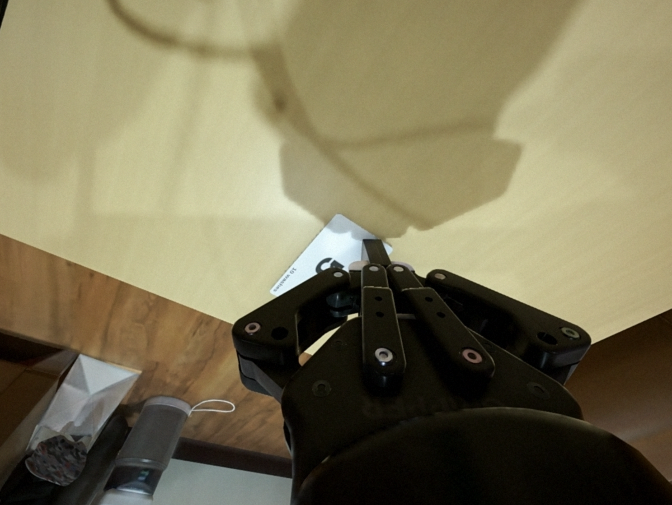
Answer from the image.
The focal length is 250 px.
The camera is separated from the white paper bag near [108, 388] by 98.7 cm.
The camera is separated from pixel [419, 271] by 19.0 cm.
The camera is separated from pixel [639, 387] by 41.5 cm.
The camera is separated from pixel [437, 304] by 9.6 cm.
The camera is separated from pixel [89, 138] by 12.7 cm.
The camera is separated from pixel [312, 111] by 12.5 cm.
